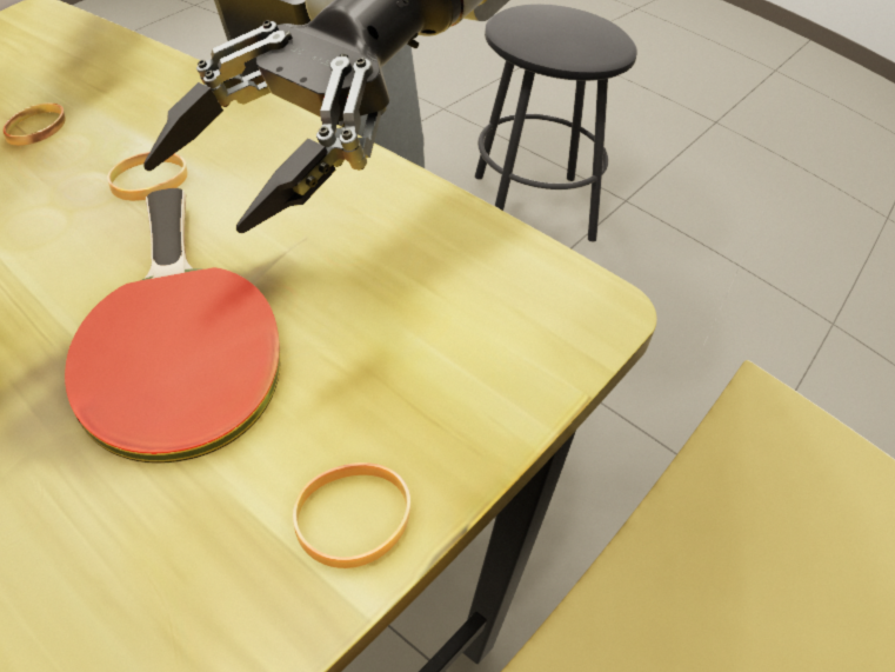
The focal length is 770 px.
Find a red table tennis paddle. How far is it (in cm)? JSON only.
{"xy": [149, 351], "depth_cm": 50.8}
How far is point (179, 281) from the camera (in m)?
0.548
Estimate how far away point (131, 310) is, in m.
0.531
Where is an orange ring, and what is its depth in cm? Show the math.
Pixel: (361, 466)
Opposite edges: (292, 515), (409, 515)
Span in the image = 409 - 292 = 117 px
Physical span ~ 6.7 cm
Depth = focal length * physical span / span in the image = 770 * 6.7 / 117 = 44.1 cm
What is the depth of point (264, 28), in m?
0.415
